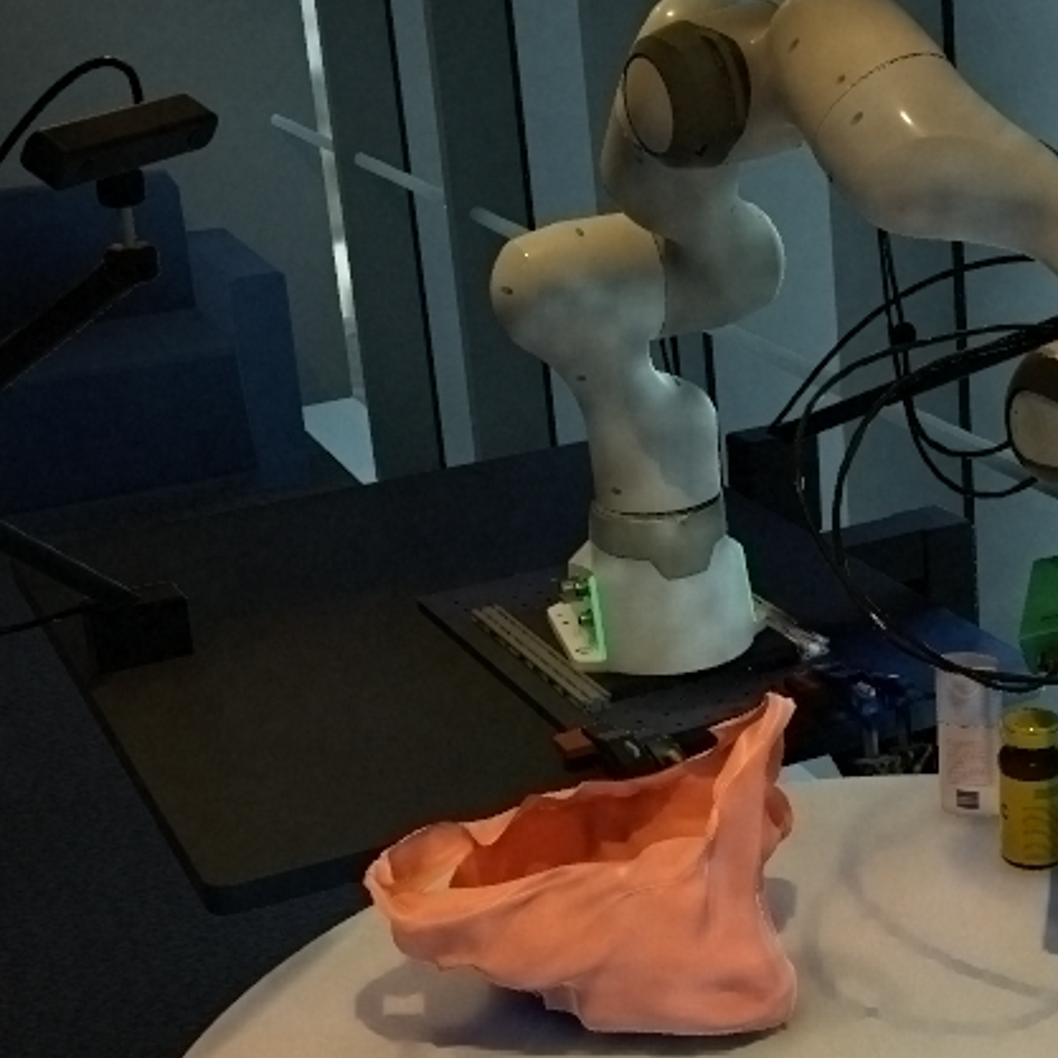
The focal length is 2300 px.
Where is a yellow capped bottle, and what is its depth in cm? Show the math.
Position in the image: (1023, 818)
Endpoints: (1032, 748), (1032, 869)
Size in the image = 869 - 748 = 121 px
Physical size ≈ 8.9 cm
Distance from the camera = focal length × physical size / size in the image = 2300 × 8.9 / 121 = 169.2 cm
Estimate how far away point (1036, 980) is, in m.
1.482
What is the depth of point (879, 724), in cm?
193.8
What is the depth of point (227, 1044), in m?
1.458
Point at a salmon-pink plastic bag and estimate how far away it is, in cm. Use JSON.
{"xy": [610, 937], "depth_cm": 139.6}
